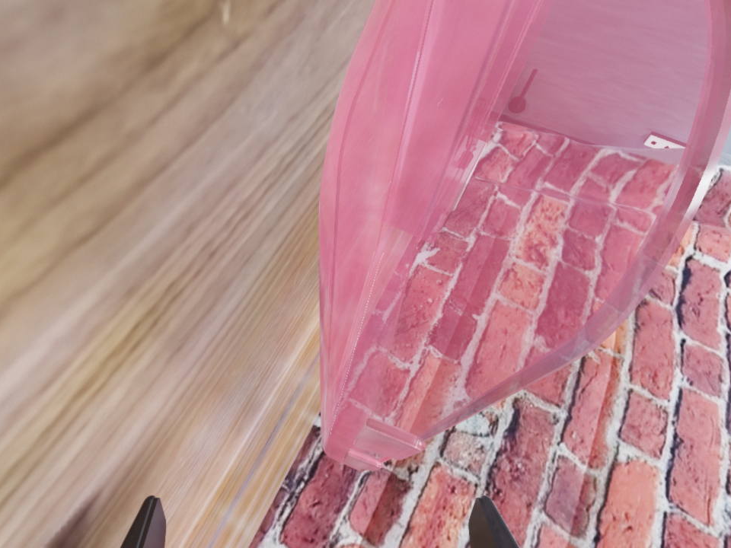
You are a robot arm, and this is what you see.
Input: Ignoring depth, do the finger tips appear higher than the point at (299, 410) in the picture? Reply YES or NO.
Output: NO
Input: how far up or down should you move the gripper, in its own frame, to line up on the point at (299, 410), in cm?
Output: down: 19.5 centimeters
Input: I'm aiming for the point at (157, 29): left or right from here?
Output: left
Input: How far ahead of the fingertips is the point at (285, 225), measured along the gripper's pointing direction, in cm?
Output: around 7.1 centimeters
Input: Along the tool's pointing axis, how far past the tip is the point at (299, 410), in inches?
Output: around 8.2 inches
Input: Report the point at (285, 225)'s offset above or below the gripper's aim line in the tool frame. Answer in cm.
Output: up: 4.2 centimeters
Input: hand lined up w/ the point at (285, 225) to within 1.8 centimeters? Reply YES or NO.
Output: NO
